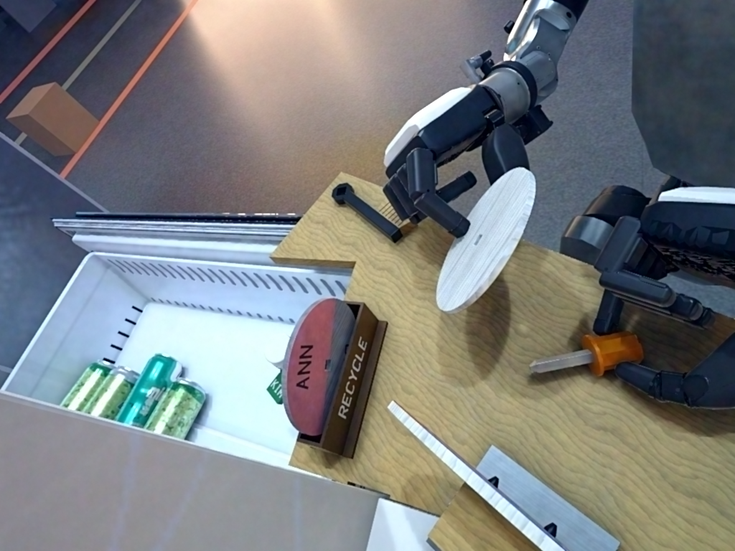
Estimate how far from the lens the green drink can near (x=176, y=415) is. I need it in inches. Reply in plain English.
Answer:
Somewhere near 27.7 inches.
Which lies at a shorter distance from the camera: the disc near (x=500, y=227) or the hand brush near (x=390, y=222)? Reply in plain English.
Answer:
The disc is the nearer one.
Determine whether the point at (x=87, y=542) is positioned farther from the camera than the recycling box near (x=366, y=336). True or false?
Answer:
False
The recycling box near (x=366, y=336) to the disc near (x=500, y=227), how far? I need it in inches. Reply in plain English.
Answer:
The distance is about 7.1 inches.
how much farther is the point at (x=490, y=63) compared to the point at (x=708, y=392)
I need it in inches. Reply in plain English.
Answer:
by 6.8 inches
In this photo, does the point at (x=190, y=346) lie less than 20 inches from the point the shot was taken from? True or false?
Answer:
False
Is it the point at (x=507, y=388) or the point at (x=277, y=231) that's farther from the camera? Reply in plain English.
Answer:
The point at (x=277, y=231) is more distant.
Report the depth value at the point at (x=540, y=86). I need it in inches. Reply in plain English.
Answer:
That's 17.1 inches.
